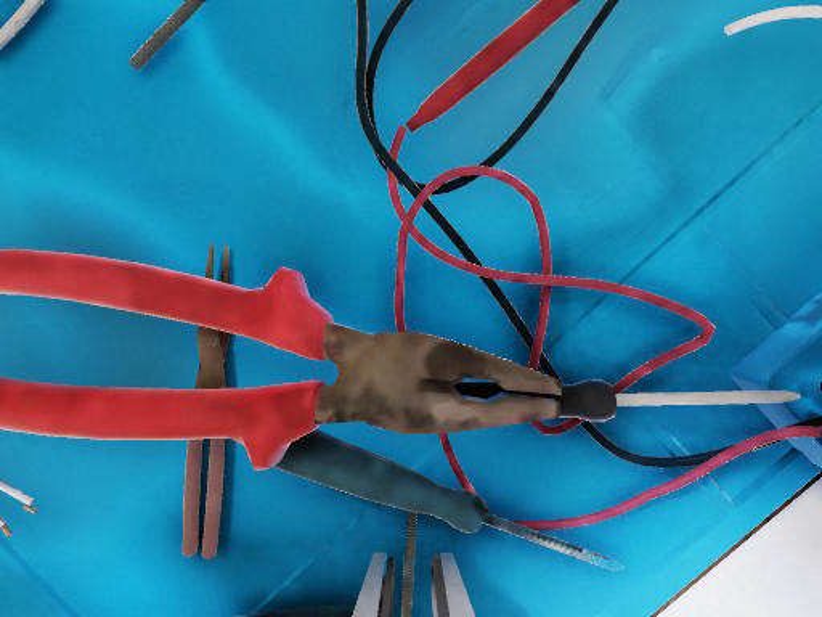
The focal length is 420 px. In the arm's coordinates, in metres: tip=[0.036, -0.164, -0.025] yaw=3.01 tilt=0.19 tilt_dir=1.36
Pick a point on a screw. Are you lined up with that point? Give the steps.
Screw: pixel (411, 547)
Where the gripper would land: (413, 560)
Offset right in the picture ≈ -0.001 m
Offset up in the picture ≈ 0.005 m
Picture right, in the arm's axes = (cos(yaw), sin(yaw)) = (cos(3.01), sin(3.01)) = (-0.991, 0.131)
Picture up, in the arm's axes = (-sin(yaw), cos(yaw)) = (-0.131, -0.991)
Move = offset right × picture right + offset up × picture up = -0.001 × (-0.991, 0.131) + 0.005 × (-0.131, -0.991) = (0.000, -0.005) m
New position = tip + move = (0.036, -0.164) + (0.000, -0.005) = (0.036, -0.169) m
Length of the move = √(0.000² + (-0.005)²) = 0.005 m
Lined up (within 0.02 m)? 0.005 < 0.02, so yes
